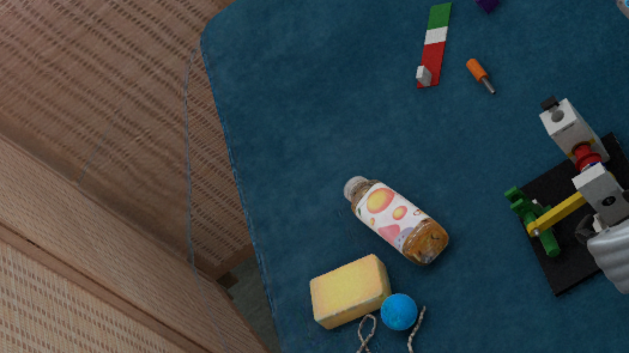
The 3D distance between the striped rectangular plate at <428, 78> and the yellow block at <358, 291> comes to 1.2 feet.
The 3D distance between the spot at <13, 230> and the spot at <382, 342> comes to 2.0 feet.
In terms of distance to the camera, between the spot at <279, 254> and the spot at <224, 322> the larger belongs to the spot at <224, 322>.
